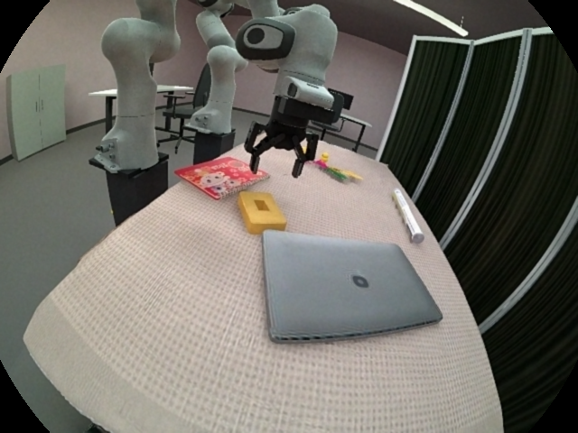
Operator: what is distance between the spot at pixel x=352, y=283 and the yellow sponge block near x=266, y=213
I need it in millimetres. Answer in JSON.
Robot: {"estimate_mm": 204}
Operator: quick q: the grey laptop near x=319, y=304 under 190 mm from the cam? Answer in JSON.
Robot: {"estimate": false}
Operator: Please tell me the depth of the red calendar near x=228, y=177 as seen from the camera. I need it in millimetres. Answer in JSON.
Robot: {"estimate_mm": 555}
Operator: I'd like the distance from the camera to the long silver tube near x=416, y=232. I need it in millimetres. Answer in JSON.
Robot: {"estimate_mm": 520}
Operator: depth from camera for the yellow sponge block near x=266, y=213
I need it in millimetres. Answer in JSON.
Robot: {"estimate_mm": 423}
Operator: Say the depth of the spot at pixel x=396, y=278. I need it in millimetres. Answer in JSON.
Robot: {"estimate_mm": 371}
